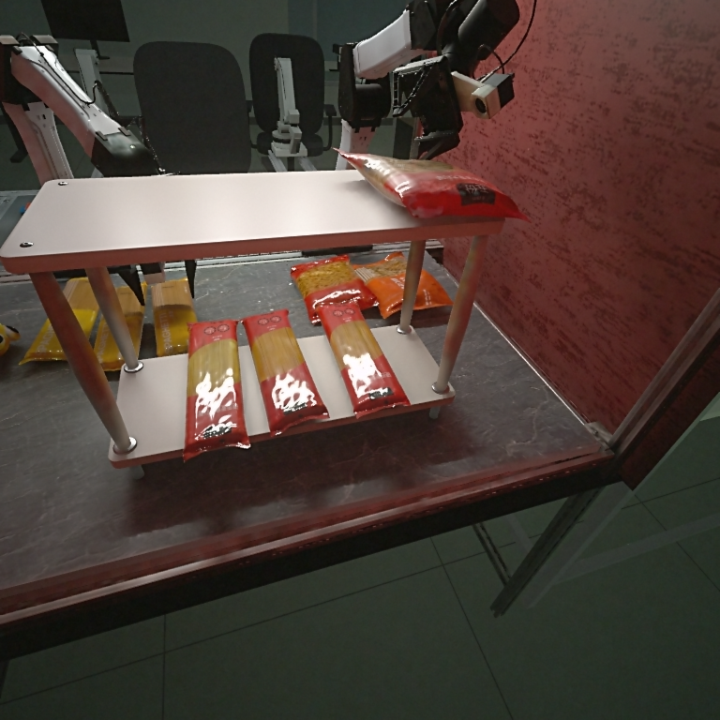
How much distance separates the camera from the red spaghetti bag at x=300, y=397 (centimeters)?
About 59.8 cm.
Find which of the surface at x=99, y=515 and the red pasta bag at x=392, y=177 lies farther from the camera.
The surface at x=99, y=515.
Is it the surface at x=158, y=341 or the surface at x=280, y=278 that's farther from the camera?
The surface at x=280, y=278.
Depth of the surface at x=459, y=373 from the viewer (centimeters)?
About 80.9 cm.
